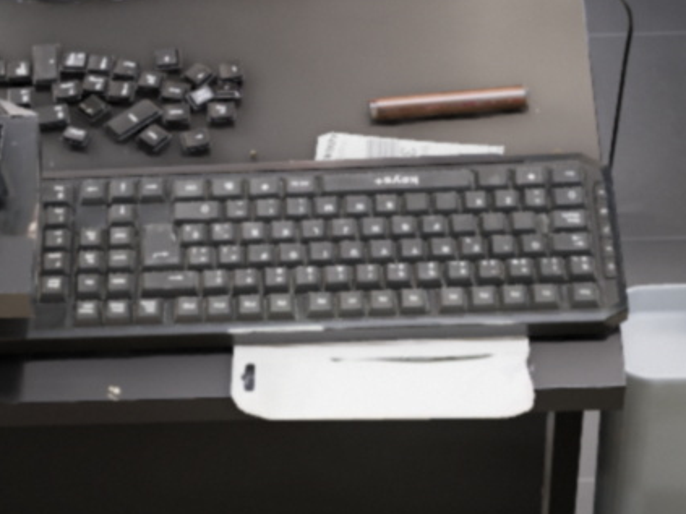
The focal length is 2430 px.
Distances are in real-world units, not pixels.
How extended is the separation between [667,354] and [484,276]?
1.529ft

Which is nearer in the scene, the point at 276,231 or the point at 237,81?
the point at 276,231

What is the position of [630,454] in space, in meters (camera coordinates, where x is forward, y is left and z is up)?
(1.959, -0.231, -0.159)

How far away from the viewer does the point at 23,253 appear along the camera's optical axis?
1.426 meters

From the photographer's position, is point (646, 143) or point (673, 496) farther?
point (646, 143)

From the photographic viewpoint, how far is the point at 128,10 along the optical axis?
5.489 feet

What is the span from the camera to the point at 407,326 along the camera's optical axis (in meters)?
1.473

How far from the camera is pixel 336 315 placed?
1.478 meters

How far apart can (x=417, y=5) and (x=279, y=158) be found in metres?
0.165

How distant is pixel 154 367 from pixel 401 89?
273 millimetres

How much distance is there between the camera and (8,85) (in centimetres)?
163.2

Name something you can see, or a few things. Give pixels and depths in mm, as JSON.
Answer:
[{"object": "brown pen", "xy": [414, 102], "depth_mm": 1591}, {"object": "black keyboard", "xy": [544, 268], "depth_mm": 1491}, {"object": "white plastic pouch", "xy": [381, 385], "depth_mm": 1461}]

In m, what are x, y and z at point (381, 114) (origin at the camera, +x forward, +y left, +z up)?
(1.592, -0.025, 0.093)

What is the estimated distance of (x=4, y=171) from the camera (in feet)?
4.832

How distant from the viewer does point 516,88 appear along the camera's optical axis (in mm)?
1595

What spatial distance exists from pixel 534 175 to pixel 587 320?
116 mm

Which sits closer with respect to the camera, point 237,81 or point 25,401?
point 25,401

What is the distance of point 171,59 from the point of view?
64.18 inches
